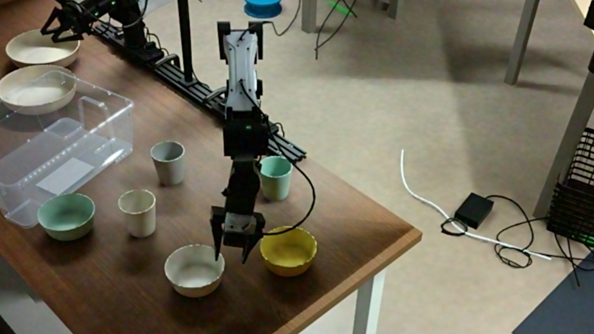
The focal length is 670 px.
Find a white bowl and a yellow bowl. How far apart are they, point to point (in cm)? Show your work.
White bowl: at (183, 269), depth ≈ 140.5 cm
Yellow bowl: at (285, 262), depth ≈ 143.4 cm
Difference across the image ≈ 21.3 cm
Depth difference = 143.4 - 140.5 = 2.9 cm
Straight-line distance = √(difference across the image² + depth difference²) = √(21.3² + 2.9²) = 21.5 cm
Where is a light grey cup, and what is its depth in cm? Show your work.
Position in the image: (171, 164)
Opposite edges: (167, 141), (167, 185)
Apparent size = 185 - 141 = 44 px
True size ≈ 10.3 cm
Depth = focal length × true size / apparent size = 670 × 10.3 / 44 = 156.8 cm
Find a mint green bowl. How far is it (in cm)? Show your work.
Position in the image: (58, 218)
Opposite edges: (37, 217), (94, 217)
Apparent size = 94 - 37 = 57 px
True size ≈ 11.7 cm
Depth = focal length × true size / apparent size = 670 × 11.7 / 57 = 137.5 cm
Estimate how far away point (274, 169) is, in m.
1.583
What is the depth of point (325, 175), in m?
1.654
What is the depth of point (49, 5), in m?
2.219
